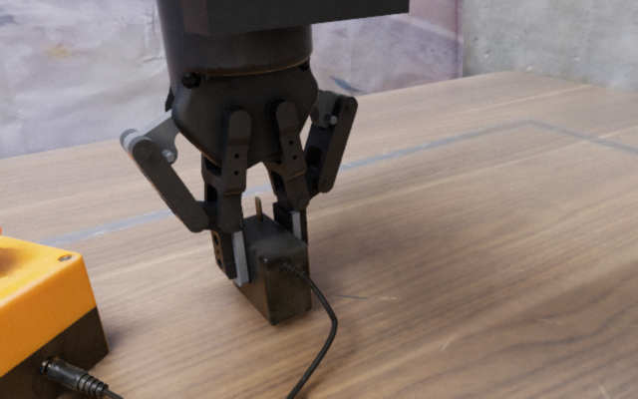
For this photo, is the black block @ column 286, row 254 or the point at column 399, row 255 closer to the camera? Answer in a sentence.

It looks like the black block @ column 286, row 254 is nearer.

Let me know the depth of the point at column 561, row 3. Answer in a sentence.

The camera is 80.9 cm from the point at column 561, row 3.

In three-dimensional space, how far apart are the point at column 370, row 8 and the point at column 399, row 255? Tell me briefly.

20.0 cm

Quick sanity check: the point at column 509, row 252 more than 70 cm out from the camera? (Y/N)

N

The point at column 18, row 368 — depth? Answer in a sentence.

I'd say 23.2 cm.

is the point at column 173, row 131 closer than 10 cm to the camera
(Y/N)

N

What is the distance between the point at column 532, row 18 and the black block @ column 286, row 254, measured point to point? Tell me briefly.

77.3 cm

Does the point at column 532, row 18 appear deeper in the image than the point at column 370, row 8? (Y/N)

Y

